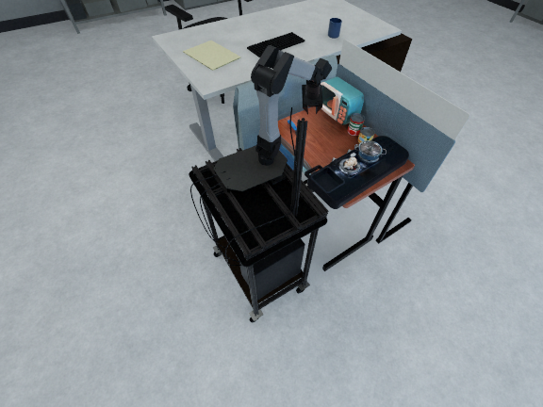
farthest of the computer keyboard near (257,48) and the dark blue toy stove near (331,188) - The computer keyboard
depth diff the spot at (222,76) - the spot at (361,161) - 41 cm
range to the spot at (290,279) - 153 cm
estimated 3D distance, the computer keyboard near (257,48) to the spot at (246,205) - 116 cm
